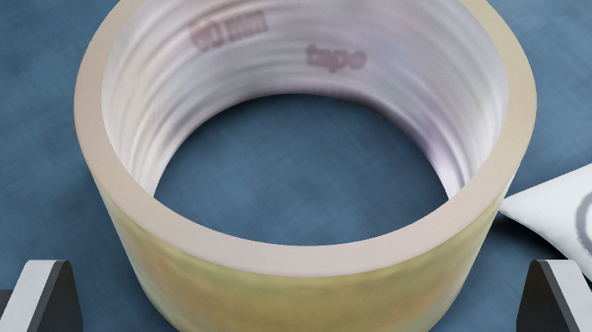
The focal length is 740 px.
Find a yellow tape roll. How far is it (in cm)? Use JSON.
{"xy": [275, 37], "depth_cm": 19.2}
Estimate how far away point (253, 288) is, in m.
0.13
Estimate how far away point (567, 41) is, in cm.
22.6
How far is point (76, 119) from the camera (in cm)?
13.9
